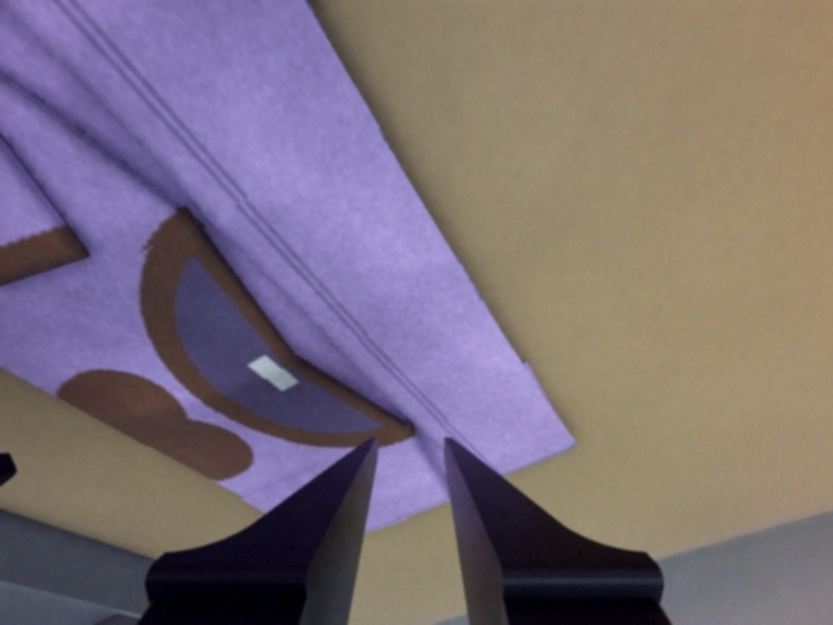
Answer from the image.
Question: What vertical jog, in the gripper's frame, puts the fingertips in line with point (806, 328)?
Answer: up: 29 millimeters

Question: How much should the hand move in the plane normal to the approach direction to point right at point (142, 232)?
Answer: left: 107 millimeters / up: 84 millimeters

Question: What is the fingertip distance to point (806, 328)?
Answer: 233 millimeters

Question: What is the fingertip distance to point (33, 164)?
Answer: 173 millimeters

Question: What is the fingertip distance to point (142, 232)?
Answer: 138 millimeters

